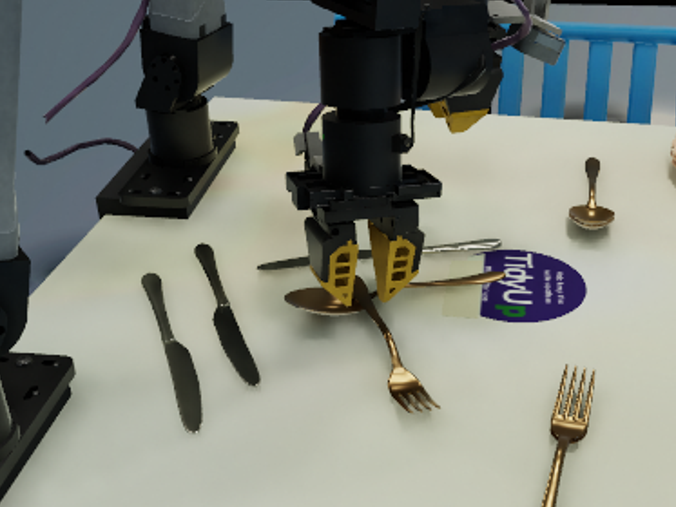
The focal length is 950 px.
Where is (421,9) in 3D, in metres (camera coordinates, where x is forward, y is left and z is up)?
(0.654, -0.057, 0.165)

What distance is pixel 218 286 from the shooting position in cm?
82.7

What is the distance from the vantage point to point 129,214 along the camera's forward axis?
960 mm

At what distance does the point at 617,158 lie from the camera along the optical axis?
3.462 ft

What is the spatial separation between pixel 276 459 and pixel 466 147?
21.80 inches

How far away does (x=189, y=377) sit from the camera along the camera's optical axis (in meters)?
0.720

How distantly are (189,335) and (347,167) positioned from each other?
0.204 meters

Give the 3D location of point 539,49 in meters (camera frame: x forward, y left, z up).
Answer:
(0.831, -0.176, 0.178)

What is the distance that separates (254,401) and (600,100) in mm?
831

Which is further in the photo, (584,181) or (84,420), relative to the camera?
(584,181)

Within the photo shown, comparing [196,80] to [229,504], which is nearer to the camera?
[229,504]

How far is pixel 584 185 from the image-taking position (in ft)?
3.268

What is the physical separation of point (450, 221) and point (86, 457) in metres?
0.430

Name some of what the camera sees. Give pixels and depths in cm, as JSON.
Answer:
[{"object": "blue chair", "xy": [649, 38], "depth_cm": 129.8}, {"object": "copper fork", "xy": [397, 390], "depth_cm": 69.5}, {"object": "silver knife", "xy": [153, 286], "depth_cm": 83.2}]

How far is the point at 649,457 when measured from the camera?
0.624m

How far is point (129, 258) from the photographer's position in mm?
888

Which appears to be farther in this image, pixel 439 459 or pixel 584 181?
pixel 584 181

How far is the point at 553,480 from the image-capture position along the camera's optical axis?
58.5cm
